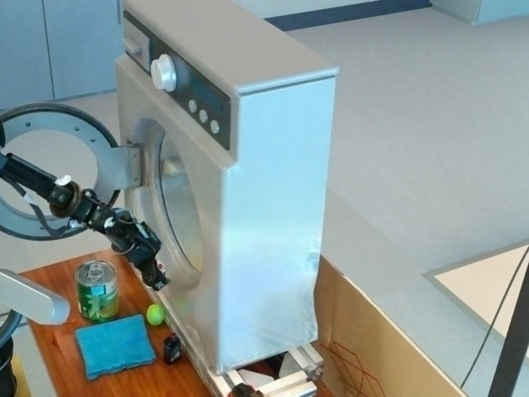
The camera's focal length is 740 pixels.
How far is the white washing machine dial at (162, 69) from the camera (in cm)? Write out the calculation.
True span ≈ 4.7 cm
Endpoints: (160, 55), (165, 90)
Span in the image = sqrt((165 - 160)^2 + (90 - 55)^2) = 35 px
Distance = focal length * true span / span in the image = 740 * 4.7 / 35 = 99.4 cm
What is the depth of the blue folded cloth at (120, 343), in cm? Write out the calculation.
True span ≈ 10.5 cm
Endpoints: (82, 355), (147, 336)
Span in the image = sqrt((147 - 82)^2 + (355 - 336)^2) = 68 px
Distance = focal length * true span / span in the image = 740 * 10.5 / 68 = 114.3 cm
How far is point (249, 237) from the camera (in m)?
0.939
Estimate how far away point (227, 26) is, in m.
0.987
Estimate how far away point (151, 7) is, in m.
1.052
